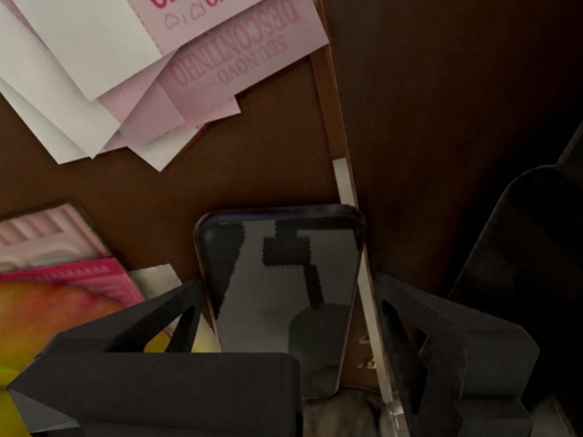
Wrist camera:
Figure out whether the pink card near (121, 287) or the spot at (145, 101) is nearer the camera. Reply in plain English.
Of the spot at (145, 101) and the pink card near (121, 287), the lower depth value goes to the spot at (145, 101).
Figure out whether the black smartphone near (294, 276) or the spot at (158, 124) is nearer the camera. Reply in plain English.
Of the spot at (158, 124) and the black smartphone near (294, 276), the lower depth value goes to the spot at (158, 124).
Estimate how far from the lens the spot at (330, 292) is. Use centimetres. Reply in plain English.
The range from the camera to the spot at (330, 292) is 16.1 centimetres.
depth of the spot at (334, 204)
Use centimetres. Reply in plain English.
The spot at (334, 204) has a depth from the camera of 13.9 centimetres.
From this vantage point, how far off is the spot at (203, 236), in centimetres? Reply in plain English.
In this image, the depth of the spot at (203, 236) is roughly 14.0 centimetres.
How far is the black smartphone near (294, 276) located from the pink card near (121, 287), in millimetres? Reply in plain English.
The straight-line distance between the black smartphone near (294, 276) and the pink card near (121, 287) is 91 millimetres.
